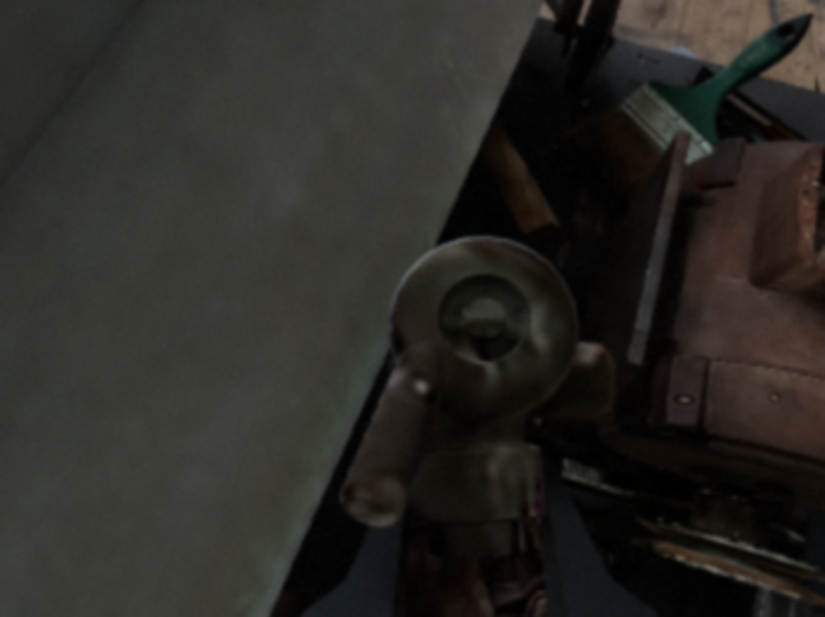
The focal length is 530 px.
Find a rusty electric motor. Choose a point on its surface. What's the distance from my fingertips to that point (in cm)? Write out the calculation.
Where the fingertips would meet: at (474, 448), depth ≈ 10.4 cm
Rusty electric motor: at (746, 384), depth ≈ 25.9 cm
Ahead = object depth - fingertip depth = 25.9 - 10.4 = 15.5 cm
Right of the fingertips ≈ 13.8 cm
Down from the fingertips ≈ 1.1 cm
Straight-line distance = sqrt(ahead^2 + right^2 + down^2) = sqrt(15.5^2 + 13.8^2 + 1.1^2) = 20.8 cm
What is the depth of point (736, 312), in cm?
27.4
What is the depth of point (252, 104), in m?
0.134
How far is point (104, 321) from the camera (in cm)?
11.3
